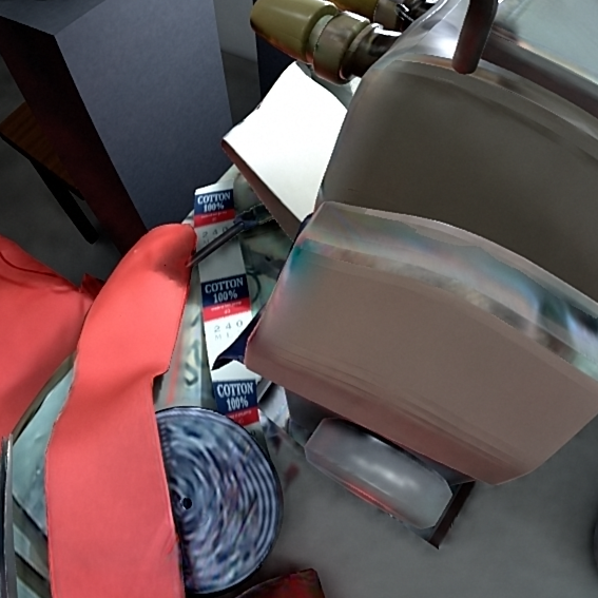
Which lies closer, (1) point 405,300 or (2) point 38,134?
(1) point 405,300

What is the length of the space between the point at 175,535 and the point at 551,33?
23.1cm

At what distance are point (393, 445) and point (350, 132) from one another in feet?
0.395

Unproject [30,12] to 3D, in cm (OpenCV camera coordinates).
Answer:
(-19.9, -20.2, 25.5)

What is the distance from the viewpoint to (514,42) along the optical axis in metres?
0.080

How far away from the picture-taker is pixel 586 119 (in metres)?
0.080

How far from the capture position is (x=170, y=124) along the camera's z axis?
389mm

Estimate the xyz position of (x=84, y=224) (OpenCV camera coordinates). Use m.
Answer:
(-0.555, -0.190, 1.116)

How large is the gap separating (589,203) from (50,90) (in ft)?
1.239

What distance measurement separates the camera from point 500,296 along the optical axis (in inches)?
3.64

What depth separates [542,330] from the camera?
0.089m

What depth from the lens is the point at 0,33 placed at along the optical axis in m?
0.284

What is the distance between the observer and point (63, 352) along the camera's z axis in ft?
1.797

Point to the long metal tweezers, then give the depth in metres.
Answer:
[3,489], 0.220 metres

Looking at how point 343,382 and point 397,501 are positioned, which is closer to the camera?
point 343,382

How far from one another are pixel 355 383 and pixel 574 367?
56 millimetres

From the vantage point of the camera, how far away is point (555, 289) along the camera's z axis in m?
0.091

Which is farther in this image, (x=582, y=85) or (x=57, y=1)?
(x=57, y=1)
